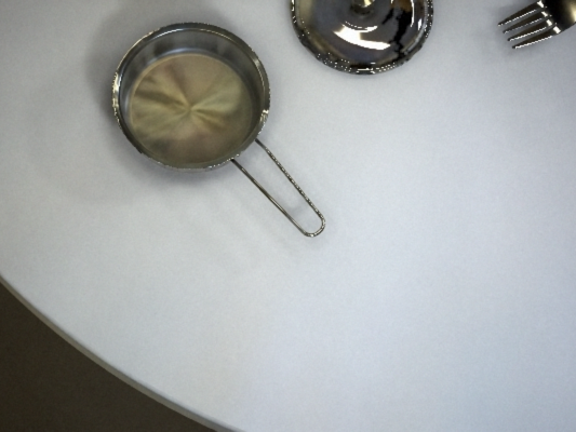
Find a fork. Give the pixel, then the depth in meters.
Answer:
(564, 18), 1.100 meters

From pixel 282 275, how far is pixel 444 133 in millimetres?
143

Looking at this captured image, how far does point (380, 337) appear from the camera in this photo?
3.370 ft

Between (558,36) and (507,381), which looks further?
(558,36)

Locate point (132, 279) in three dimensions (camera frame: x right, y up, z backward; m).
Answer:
(-0.096, -0.039, -1.030)

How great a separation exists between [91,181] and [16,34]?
113 mm

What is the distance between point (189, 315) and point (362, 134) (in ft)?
0.54

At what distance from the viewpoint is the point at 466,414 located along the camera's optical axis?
101.5cm

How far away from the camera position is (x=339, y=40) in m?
1.08

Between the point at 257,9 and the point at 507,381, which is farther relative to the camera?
the point at 257,9

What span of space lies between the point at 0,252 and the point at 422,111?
0.927 feet

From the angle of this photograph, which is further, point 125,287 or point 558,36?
point 558,36

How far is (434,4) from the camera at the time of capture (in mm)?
1100

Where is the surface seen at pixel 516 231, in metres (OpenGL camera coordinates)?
(0.144, -0.010, -1.054)

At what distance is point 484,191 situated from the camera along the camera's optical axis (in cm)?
106.1

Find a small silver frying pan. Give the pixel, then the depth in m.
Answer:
(165, 90), 1.069 m

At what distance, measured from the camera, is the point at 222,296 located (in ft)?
3.38

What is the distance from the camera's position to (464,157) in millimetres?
1067

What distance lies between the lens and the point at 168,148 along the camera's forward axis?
1057 mm
